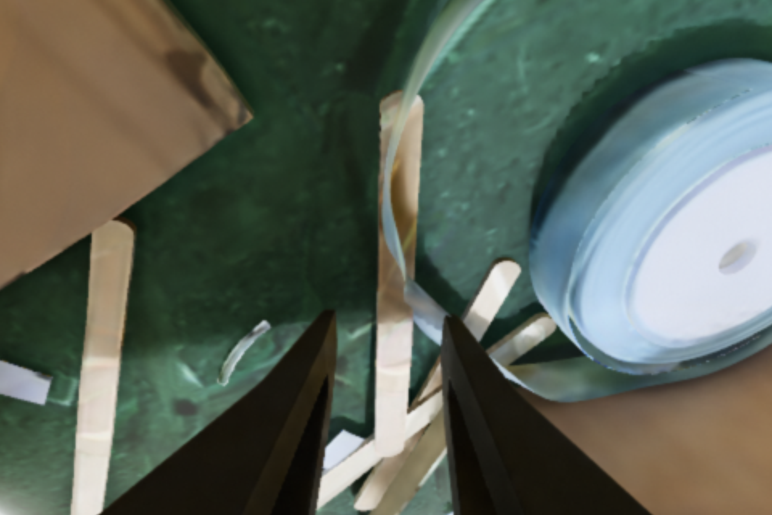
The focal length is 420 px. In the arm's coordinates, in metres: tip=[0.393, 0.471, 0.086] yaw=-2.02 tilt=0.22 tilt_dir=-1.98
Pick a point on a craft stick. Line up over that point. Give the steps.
Craft stick: pixel (388, 309)
Spot straight below the gripper: (383, 309)
Gap right in the picture ≈ 0.001 m
Gap up in the picture ≈ 0.000 m
Picture right, in the arm's axes = (cos(yaw), sin(yaw)) = (cos(-2.02), sin(-2.02)) = (-0.434, -0.901)
Picture up, in the arm's axes = (-sin(yaw), cos(yaw)) = (0.901, -0.434)
Move = gap right × picture right + gap up × picture up = 0.001 × (-0.434, -0.901) + 0.000 × (0.901, -0.434) = (0.000, -0.001) m
New position = tip + move = (0.393, 0.471) + (0.000, -0.001) = (0.393, 0.470) m
Distance to move = √(0.000² + (-0.001)²) = 0.001 m
Lined up before the move (within 0.02 m)? 0.001 < 0.02, so yes
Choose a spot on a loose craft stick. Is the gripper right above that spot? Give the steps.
Loose craft stick: pixel (489, 301)
Spot straight below the gripper: (383, 309)
Gap right in the picture ≈ 0.032 m
Gap up in the picture ≈ -0.004 m
Picture right, in the arm's axes = (cos(yaw), sin(yaw)) = (cos(-2.02), sin(-2.02)) = (-0.434, -0.901)
Picture up, in the arm's axes = (-sin(yaw), cos(yaw)) = (0.901, -0.434)
Move = gap right × picture right + gap up × picture up = 0.032 × (-0.434, -0.901) + (-0.004) × (0.901, -0.434) = (-0.017, -0.027) m
New position = tip + move = (0.393, 0.471) + (-0.017, -0.027) = (0.376, 0.444) m
Distance to move = √((-0.017)² + (-0.027)²) = 0.032 m
Lined up (within 0.02 m)? 0.032 ≥ 0.02, so no
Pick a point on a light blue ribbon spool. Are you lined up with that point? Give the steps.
Light blue ribbon spool: pixel (674, 285)
Spot straight below the gripper: (383, 309)
Gap right in the picture ≈ 0.071 m
Gap up in the picture ≈ 0.012 m
Picture right, in the arm's axes = (cos(yaw), sin(yaw)) = (cos(-2.02), sin(-2.02)) = (-0.434, -0.901)
Picture up, in the arm's axes = (-sin(yaw), cos(yaw)) = (0.901, -0.434)
Move = gap right × picture right + gap up × picture up = 0.071 × (-0.434, -0.901) + 0.012 × (0.901, -0.434) = (-0.020, -0.069) m
New position = tip + move = (0.393, 0.471) + (-0.020, -0.069) = (0.373, 0.402) m
Distance to move = √((-0.020)² + (-0.069)²) = 0.072 m
Lined up (within 0.02 m)? 0.072 ≥ 0.02, so no
